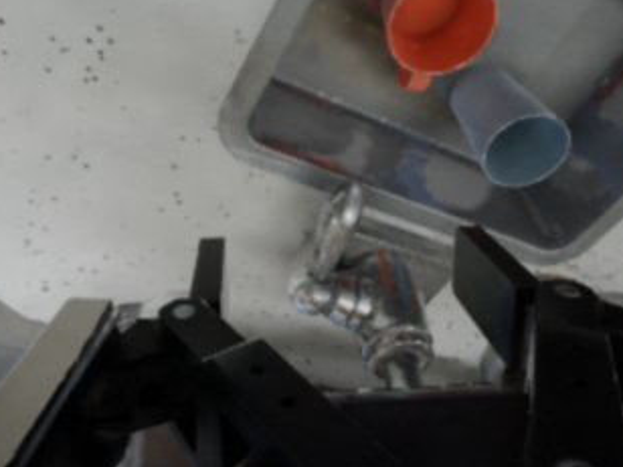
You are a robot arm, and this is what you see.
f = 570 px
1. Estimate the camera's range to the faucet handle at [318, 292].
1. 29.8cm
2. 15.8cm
1
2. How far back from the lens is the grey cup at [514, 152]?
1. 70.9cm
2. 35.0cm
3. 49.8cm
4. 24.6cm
2
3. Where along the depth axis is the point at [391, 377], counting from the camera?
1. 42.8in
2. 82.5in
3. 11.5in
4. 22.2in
3
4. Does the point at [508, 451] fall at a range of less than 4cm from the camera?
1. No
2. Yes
1
